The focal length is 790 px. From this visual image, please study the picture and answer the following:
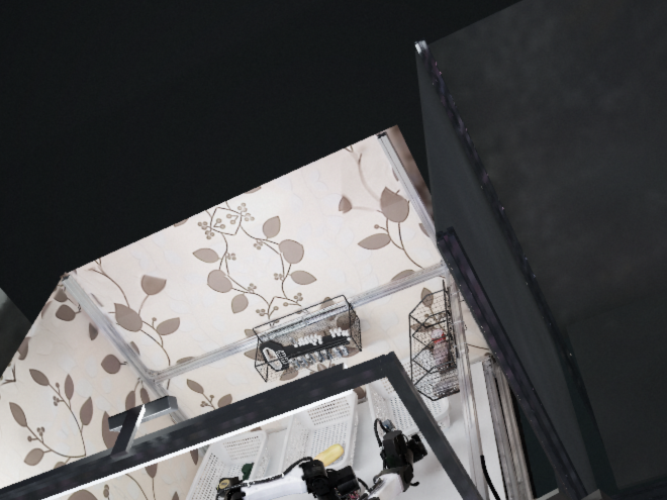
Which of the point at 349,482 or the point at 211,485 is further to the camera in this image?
the point at 211,485

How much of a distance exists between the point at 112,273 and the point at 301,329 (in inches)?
26.67

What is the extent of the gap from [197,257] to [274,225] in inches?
11.60

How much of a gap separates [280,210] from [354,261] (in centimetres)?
30.2

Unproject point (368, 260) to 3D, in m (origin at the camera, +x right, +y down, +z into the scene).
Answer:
(0.116, 0.034, 2.619)

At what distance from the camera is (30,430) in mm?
2311

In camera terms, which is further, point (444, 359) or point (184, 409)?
point (184, 409)

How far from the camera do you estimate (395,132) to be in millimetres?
2376

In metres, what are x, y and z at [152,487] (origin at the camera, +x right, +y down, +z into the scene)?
(-0.624, 0.817, 2.726)

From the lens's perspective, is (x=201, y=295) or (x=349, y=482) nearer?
(x=349, y=482)

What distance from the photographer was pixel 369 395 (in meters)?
2.734

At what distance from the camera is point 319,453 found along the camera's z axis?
2.790 meters

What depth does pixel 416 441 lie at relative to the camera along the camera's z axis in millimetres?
2325

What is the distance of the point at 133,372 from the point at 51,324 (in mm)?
421

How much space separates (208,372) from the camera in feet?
9.554

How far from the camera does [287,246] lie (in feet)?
8.568

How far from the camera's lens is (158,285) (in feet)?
8.936
